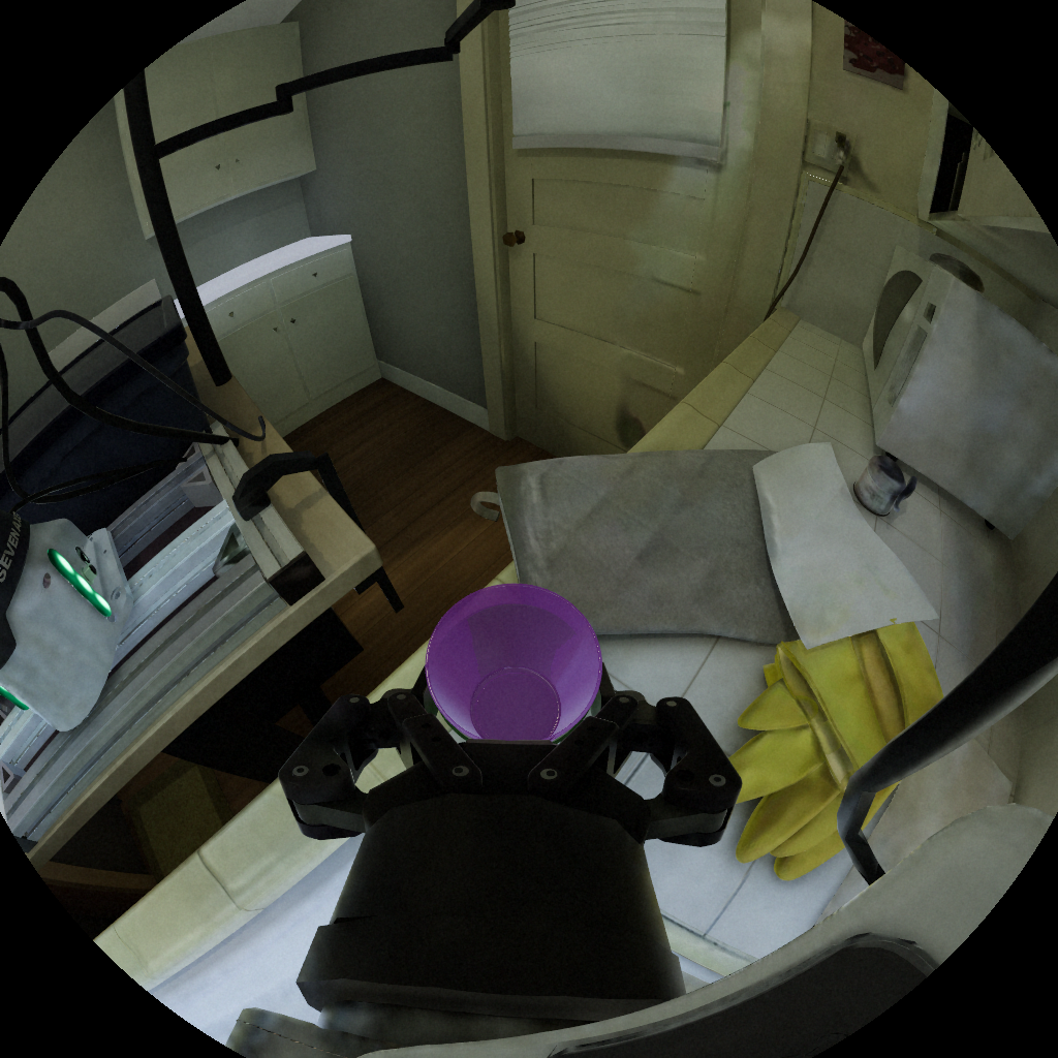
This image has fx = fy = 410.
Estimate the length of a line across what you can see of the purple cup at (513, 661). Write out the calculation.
True span ≈ 7.8 cm
Opposite edges: (425, 660), (602, 664)
Span in pixels = √((602 - 425)² + (664 - 660)²) = 177 px
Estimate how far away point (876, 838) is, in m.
0.158
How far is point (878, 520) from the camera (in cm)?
34.5
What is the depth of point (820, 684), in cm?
19.7
